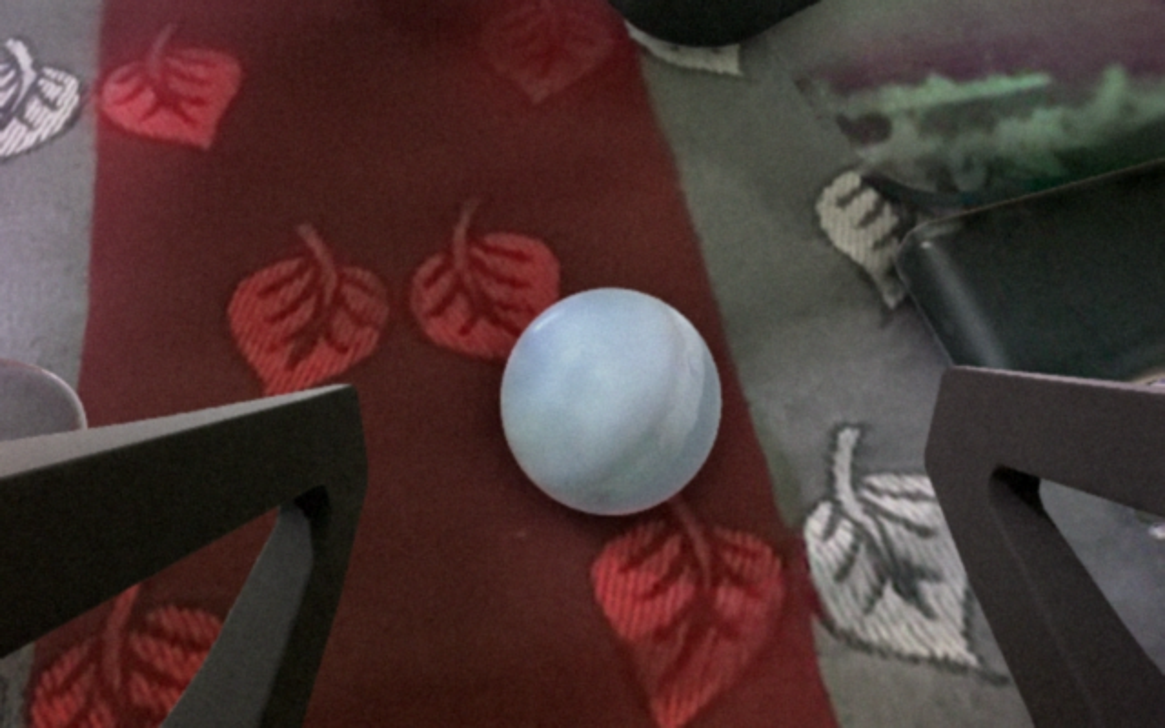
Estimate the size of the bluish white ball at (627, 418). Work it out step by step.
Real size ≈ 5.7 cm
Edges: (531, 322), (689, 480)
Apparent size = √((689 − 531)² + (480 − 322)²) = 223 px
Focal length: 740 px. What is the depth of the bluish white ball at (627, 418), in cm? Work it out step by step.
Depth = focal length × real size ÷ apparent size = 740 × 5.7 ÷ 223 = 18.9 cm
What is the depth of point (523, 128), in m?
0.261
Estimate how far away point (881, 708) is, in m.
0.184
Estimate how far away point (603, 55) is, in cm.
27.8
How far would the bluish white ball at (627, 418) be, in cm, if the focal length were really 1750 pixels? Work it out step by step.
Depth = focal length × real size ÷ apparent size = 1750 × 5.7 ÷ 223 = 44.7 cm
